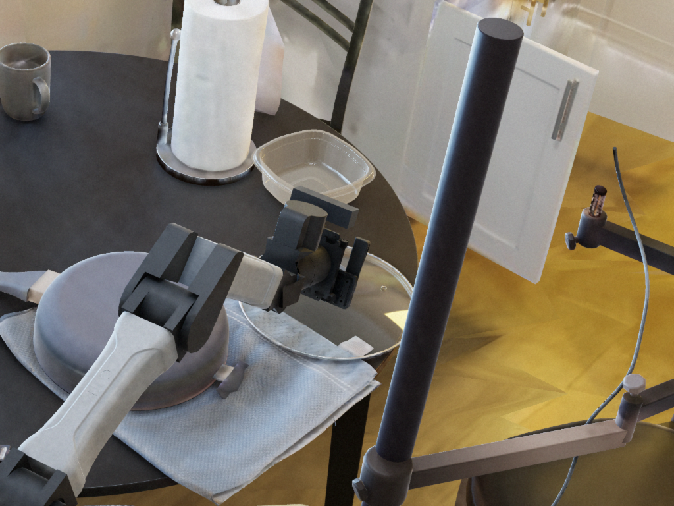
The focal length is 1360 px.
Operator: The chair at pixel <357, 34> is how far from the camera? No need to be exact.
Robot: About 2.9 m.
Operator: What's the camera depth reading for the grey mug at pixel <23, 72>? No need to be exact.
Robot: About 2.2 m.
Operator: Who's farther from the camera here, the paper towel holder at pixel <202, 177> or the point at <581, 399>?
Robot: The point at <581, 399>.
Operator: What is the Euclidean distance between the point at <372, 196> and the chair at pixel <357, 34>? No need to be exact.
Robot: About 0.7 m.
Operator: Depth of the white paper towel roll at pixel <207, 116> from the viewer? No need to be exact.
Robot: About 2.1 m.
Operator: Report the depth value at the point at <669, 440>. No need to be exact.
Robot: About 2.2 m.
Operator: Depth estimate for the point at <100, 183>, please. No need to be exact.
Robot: About 2.2 m.
